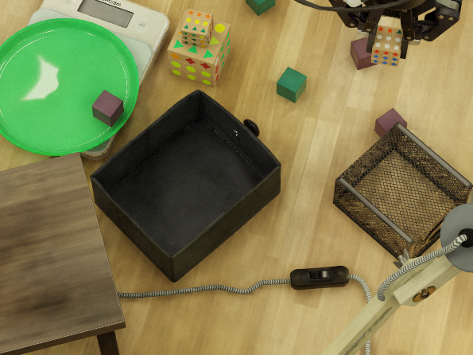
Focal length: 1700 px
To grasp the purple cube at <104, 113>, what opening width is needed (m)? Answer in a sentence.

My estimate is 0.03 m.

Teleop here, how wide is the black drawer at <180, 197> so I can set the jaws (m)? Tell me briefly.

0.19 m, roughly.

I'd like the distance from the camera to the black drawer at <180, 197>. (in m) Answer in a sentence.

Its depth is about 1.87 m.

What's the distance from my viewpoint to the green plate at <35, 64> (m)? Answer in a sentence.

I'd estimate 1.93 m.

